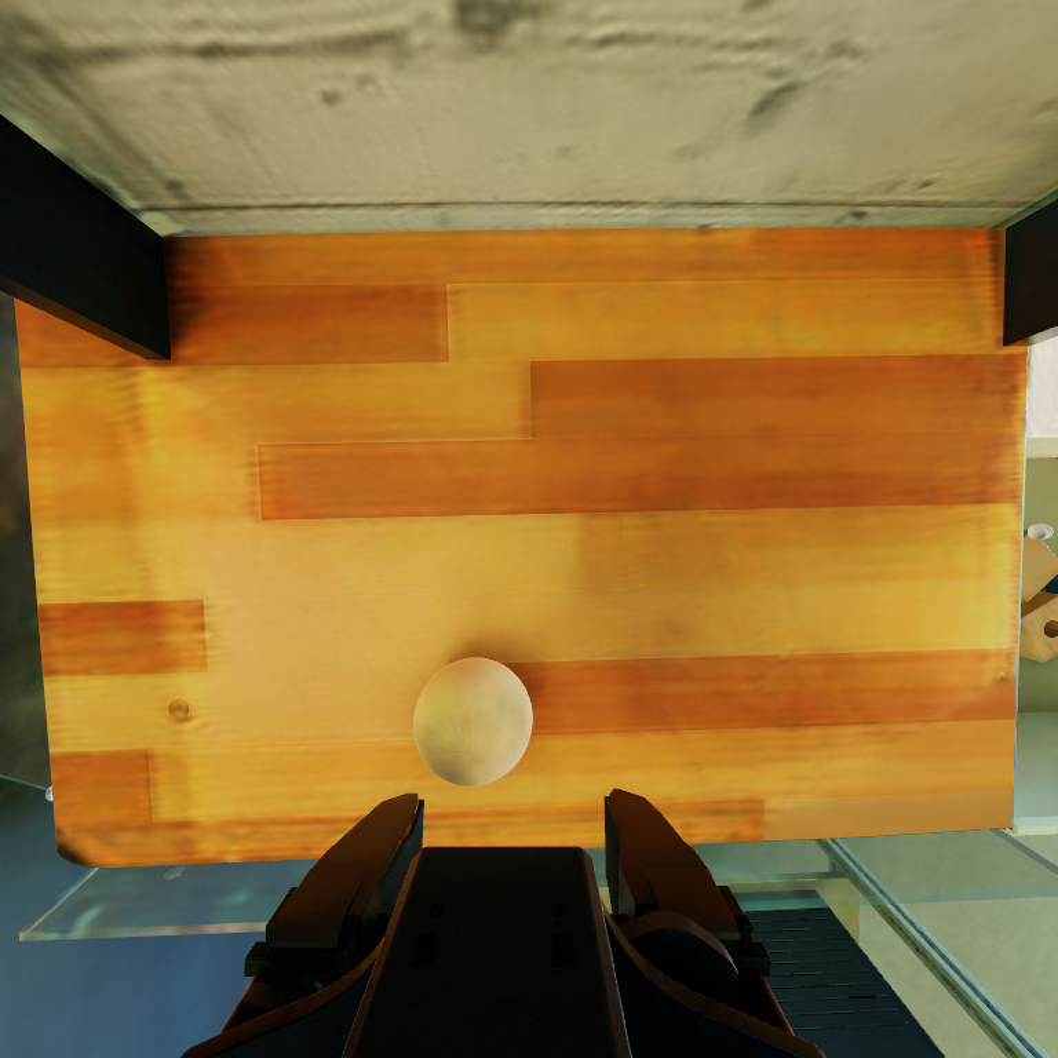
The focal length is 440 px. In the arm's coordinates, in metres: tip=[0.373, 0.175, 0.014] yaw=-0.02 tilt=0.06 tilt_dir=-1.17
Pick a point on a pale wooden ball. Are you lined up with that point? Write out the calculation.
Pale wooden ball: at (480, 730)
Spot straight below the gripper: (515, 735)
Gap right in the image ≈ -0.011 m
Gap up in the image ≈ 0.024 m
Image right, in the arm's axes = (cos(yaw), sin(yaw)) = (cos(-0.02), sin(-0.02)) = (1.000, -0.020)
Image up, in the arm's axes = (-sin(yaw), cos(yaw)) = (0.020, 1.000)
Move = gap right × image right + gap up × image up = -0.011 × (1.000, -0.020) + 0.024 × (0.020, 1.000) = (-0.011, 0.024) m
Target = tip + move = (0.373, 0.175) + (-0.011, 0.024) = (0.362, 0.199) m
Length of the move = √((-0.011)² + 0.024²) = 0.026 m
Lined up (within 0.02 m)? 0.026 ≥ 0.02, so no
